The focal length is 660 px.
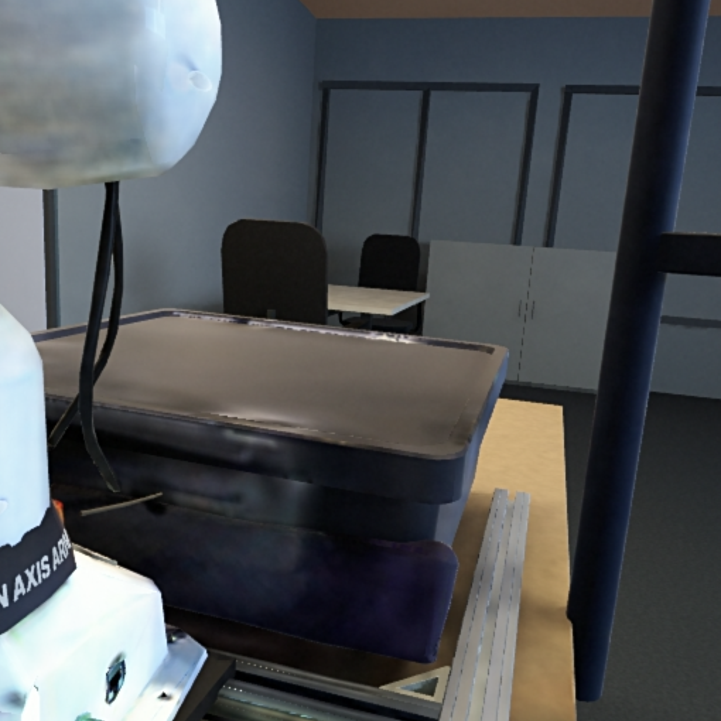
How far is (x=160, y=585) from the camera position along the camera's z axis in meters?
0.47

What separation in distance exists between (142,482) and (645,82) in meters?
0.46

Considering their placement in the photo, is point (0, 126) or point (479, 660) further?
point (479, 660)

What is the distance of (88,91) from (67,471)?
1.115ft

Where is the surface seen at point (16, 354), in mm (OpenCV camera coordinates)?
(-135, -2, 260)

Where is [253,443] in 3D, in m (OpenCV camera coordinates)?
(-0.067, 0.052, 0.415)

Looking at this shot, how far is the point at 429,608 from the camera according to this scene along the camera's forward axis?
41.7 centimetres

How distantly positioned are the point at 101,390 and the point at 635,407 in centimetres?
40.7

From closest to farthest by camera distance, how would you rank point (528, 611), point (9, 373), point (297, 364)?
point (9, 373), point (528, 611), point (297, 364)

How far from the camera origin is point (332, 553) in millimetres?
427

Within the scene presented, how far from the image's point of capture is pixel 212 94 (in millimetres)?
251

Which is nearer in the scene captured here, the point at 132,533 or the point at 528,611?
the point at 132,533

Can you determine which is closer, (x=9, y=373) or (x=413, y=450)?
(x=9, y=373)

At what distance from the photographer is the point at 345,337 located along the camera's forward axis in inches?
31.44

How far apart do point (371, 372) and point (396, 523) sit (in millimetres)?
224

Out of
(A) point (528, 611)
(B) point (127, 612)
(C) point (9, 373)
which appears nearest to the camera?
(C) point (9, 373)

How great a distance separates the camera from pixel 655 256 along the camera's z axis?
19.27 inches

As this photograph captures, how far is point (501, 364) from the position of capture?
26.30 inches

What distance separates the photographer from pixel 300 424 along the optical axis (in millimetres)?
449

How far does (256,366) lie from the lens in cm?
61.0

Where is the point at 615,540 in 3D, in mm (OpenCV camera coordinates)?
(205, 145, 527)

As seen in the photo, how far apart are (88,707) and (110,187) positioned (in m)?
0.24

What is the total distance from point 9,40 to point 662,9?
443 millimetres
